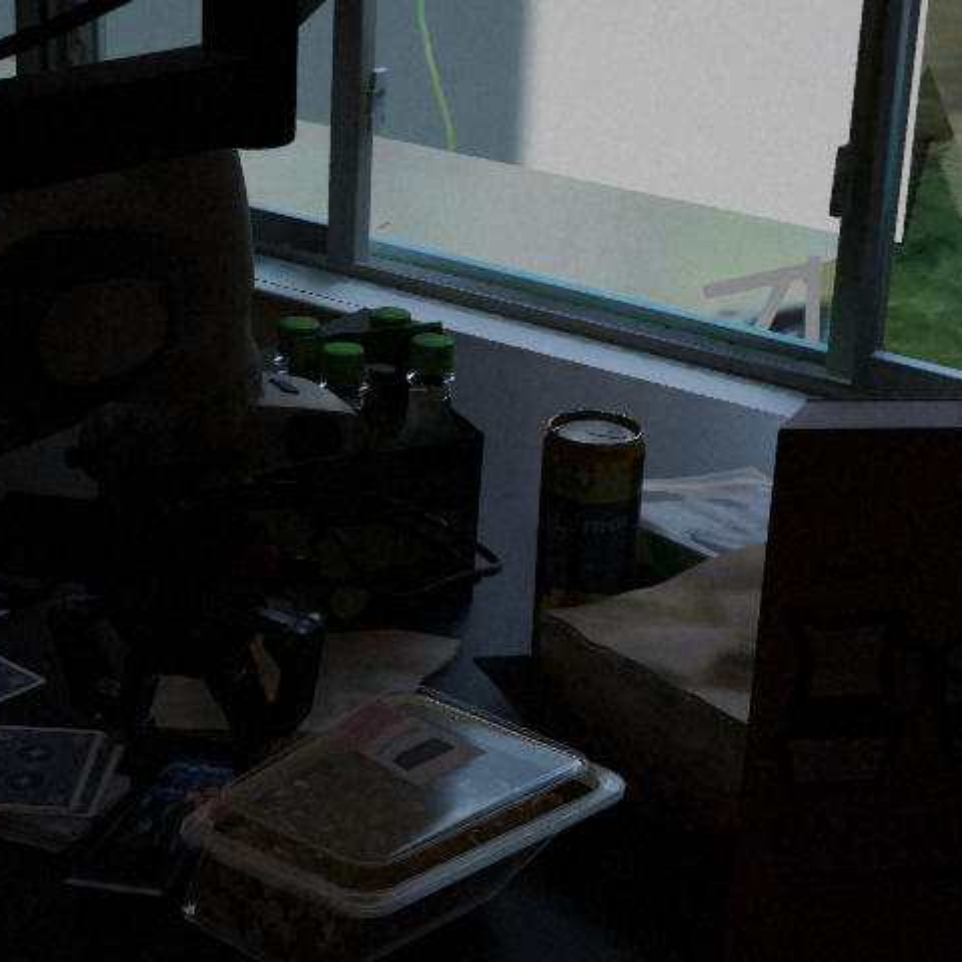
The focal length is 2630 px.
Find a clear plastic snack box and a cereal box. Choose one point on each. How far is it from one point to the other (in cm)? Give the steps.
Clear plastic snack box: pixel (455, 832), depth ~ 119.2 cm
Cereal box: pixel (920, 640), depth ~ 116.1 cm
Difference in the image plane ~ 22.5 cm
Depth difference = 119.2 - 116.1 = 3.1 cm
Straight-line distance = sqrt(difference in the image plane**2 + depth difference**2) = sqrt(22.5**2 + 3.1**2) = 22.7 cm
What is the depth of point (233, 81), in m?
0.64
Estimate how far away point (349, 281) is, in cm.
289.7
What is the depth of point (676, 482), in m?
1.76
